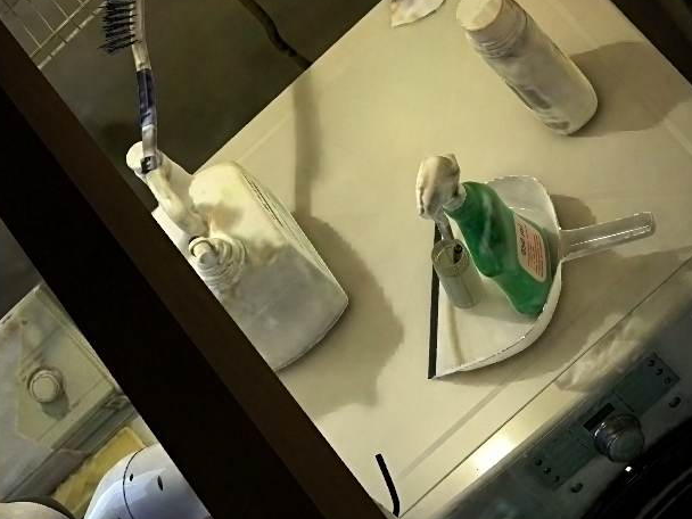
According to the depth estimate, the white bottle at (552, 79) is 3.14 meters from the camera.
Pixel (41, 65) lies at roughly 3.38 meters from the camera.
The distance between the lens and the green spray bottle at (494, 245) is 3.05 meters.
